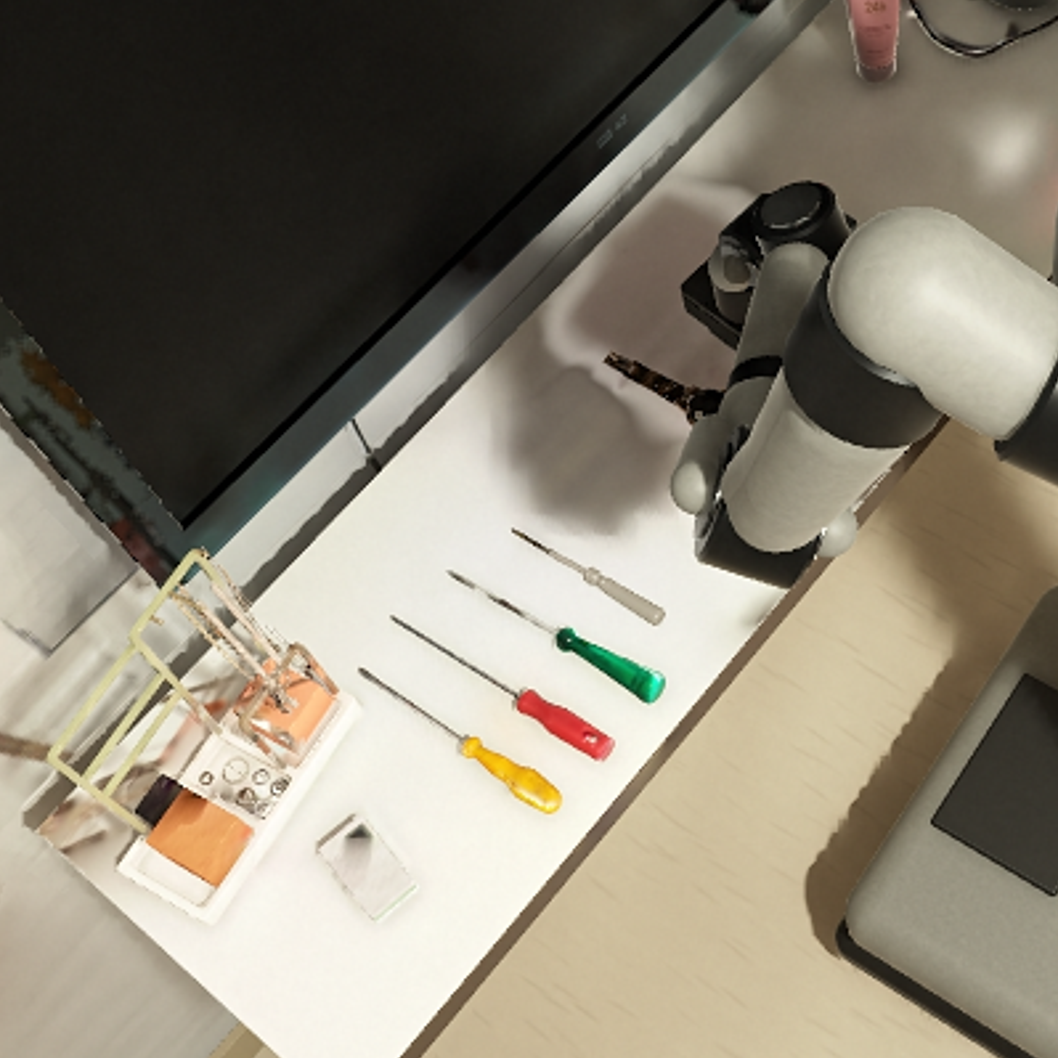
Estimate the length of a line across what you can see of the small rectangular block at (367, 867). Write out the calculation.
Actual size ≈ 7.4 cm
Opposite edges: (339, 832), (398, 906)
Size in pixels = sqrt((398 - 339)^2 + (906 - 832)^2) = 95 px
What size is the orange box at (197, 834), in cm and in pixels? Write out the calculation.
Actual size ≈ 6.4 cm
Opposite edges: (164, 812), (235, 860)
Size in pixels = sqrt((235 - 164)^2 + (860 - 812)^2) = 86 px
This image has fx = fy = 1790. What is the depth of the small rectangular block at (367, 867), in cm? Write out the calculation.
Distance = focal length * actual size / size in pixels = 1790 * 7.4 / 95 = 139.4 cm
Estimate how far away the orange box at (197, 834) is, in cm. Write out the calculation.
Distance = focal length * actual size / size in pixels = 1790 * 6.4 / 86 = 133.2 cm
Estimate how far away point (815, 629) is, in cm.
222.3
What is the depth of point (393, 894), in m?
1.327
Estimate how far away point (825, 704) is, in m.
2.174
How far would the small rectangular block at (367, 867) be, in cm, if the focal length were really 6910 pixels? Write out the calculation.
Distance = focal length * actual size / size in pixels = 6910 * 7.4 / 95 = 538.3 cm
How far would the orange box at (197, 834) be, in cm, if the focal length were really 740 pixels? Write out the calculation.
Distance = focal length * actual size / size in pixels = 740 * 6.4 / 86 = 55.1 cm
